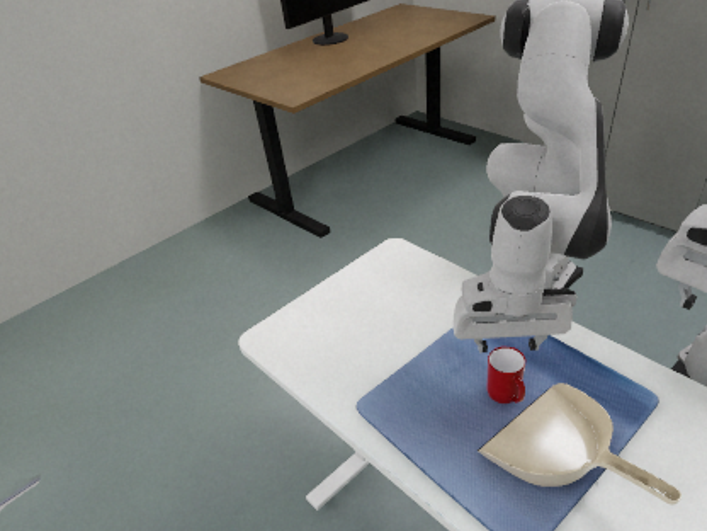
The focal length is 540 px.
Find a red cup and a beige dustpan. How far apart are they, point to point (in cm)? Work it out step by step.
Red cup: pixel (503, 361), depth ≈ 106.7 cm
Beige dustpan: pixel (570, 424), depth ≈ 100.6 cm
Gap across the image ≈ 15.5 cm
Depth gap = 106.7 - 100.6 = 6.1 cm
Straight-line distance = √(gap across the image² + depth gap²) = √(15.5² + 6.1²) = 16.7 cm
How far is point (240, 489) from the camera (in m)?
1.813
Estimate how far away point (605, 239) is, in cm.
85.0
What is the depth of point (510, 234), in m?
0.794
